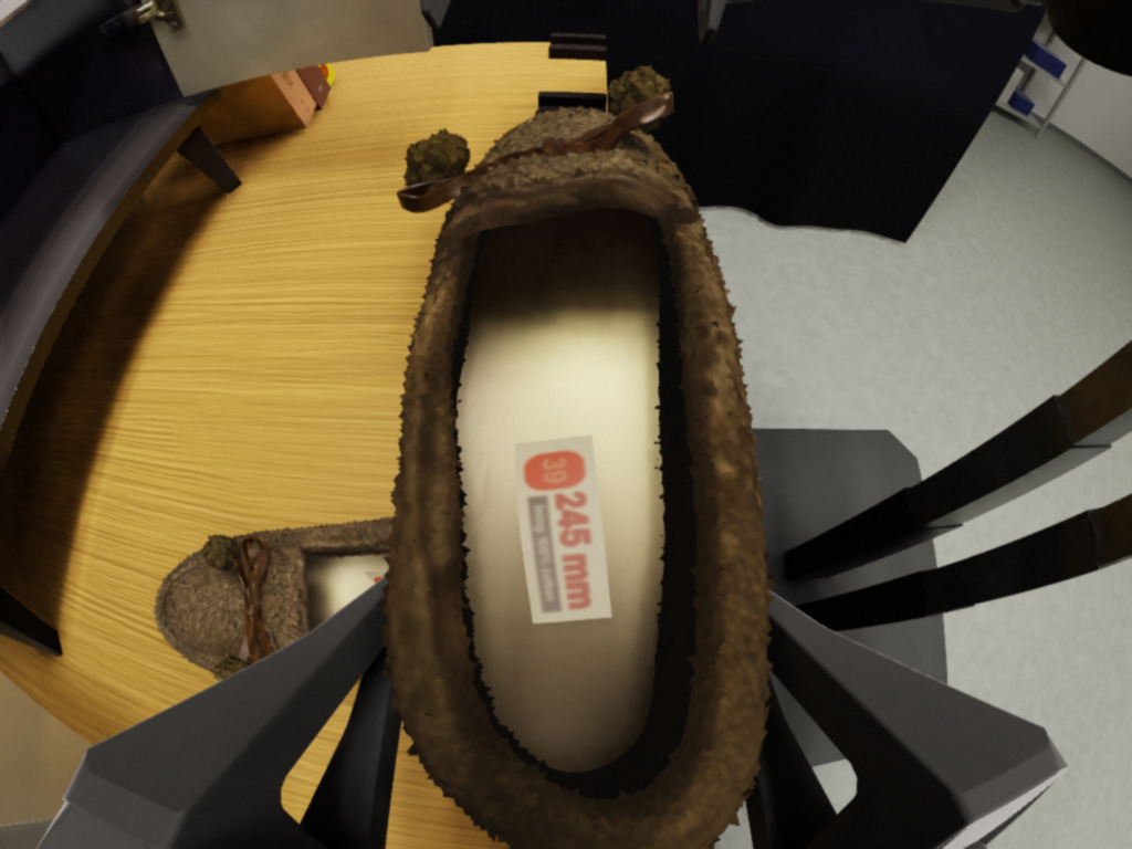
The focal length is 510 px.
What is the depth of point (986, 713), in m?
0.04
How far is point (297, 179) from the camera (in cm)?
44.0
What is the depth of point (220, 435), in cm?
31.9
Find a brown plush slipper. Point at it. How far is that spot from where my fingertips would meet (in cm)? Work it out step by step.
Where the fingertips would meet: at (563, 595), depth ≈ 10.6 cm
Brown plush slipper: at (566, 459), depth ≈ 12.2 cm
Ahead = object depth − fingertip depth = 12.2 − 10.6 = 1.6 cm
Right of the fingertips ≈ 0.1 cm
Down from the fingertips ≈ -2.9 cm
Straight-line distance = √(ahead² + right² + down²) = √(1.6² + 0.1² + (-2.9)²) = 3.3 cm
